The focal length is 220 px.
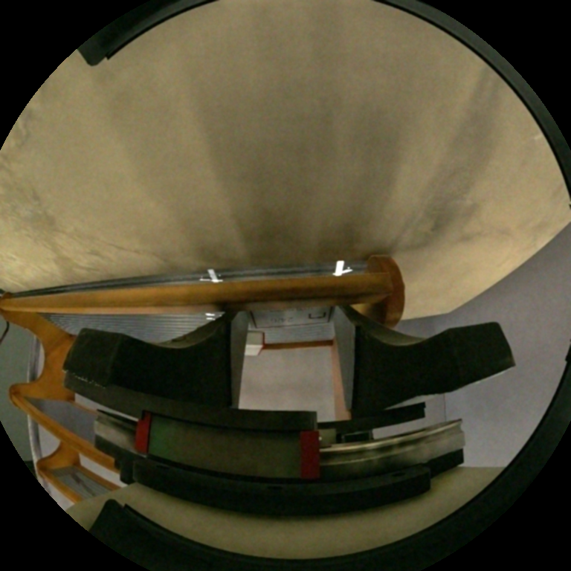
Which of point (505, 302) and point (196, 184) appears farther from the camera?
point (505, 302)

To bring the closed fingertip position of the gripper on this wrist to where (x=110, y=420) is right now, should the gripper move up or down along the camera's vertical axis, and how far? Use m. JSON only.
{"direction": "down", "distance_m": 0.023}

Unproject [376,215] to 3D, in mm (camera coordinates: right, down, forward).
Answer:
(42, -32, 91)

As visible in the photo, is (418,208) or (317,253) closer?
(418,208)

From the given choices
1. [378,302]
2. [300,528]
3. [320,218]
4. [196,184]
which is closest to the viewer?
[300,528]

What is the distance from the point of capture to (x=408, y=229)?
10.0 centimetres

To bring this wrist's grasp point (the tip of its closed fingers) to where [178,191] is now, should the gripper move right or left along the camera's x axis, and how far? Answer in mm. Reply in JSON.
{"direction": "left", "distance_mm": 45}

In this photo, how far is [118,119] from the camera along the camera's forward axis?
0.039 metres

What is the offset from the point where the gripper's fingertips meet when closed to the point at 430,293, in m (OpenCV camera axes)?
(0.147, 0.001, 0.048)

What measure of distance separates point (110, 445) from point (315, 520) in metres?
0.043

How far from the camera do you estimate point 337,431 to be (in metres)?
0.064

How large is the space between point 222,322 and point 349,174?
0.285 ft

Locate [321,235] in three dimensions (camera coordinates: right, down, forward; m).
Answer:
(0.018, -0.025, 0.105)

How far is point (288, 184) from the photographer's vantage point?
7.5 centimetres

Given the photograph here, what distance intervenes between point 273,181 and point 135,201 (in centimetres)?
5.9

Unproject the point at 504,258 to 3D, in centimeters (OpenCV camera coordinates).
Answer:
(20.0, -2.5, 12.5)

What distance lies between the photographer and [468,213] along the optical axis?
0.083m

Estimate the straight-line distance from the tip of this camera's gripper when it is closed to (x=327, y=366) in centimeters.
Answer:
22.2

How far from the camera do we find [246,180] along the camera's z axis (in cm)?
7.2

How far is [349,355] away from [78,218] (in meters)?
0.158

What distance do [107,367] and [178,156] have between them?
0.215 ft

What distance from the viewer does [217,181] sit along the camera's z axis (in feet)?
0.232

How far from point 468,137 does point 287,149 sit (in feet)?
0.226

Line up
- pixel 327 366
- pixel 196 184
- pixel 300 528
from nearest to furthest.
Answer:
pixel 300 528 < pixel 196 184 < pixel 327 366

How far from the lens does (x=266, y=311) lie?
134 mm

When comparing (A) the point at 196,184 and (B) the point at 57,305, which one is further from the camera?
(B) the point at 57,305

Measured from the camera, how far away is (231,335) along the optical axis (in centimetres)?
10.7
